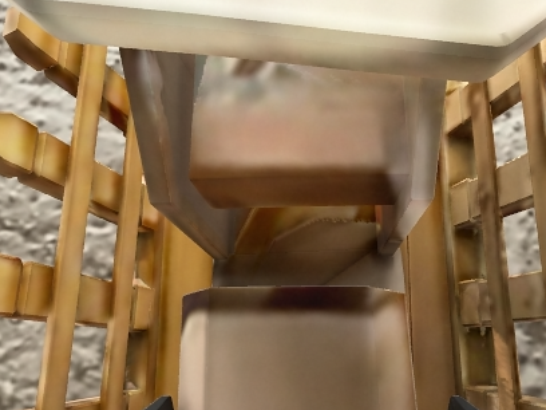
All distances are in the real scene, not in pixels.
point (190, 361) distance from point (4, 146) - 4.7 inches
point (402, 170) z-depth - 5.2 inches
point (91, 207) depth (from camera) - 8.2 inches
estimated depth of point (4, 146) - 6.7 inches
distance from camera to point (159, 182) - 5.3 inches
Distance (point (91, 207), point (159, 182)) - 3.5 inches
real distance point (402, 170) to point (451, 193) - 4.3 inches
